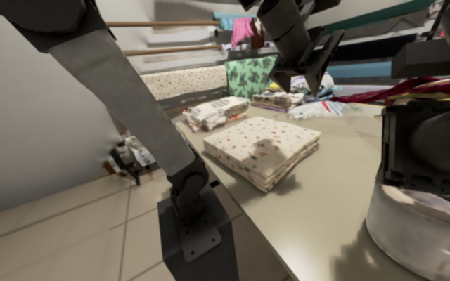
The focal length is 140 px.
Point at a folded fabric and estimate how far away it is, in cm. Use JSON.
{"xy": [292, 99], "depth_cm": 81.4}
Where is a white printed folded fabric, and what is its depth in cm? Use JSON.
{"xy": [204, 115], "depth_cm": 73.7}
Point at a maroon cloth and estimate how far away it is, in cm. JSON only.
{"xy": [406, 86], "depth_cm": 59.7}
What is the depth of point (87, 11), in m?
0.130
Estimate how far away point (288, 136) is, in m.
0.449
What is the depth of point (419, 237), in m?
0.180
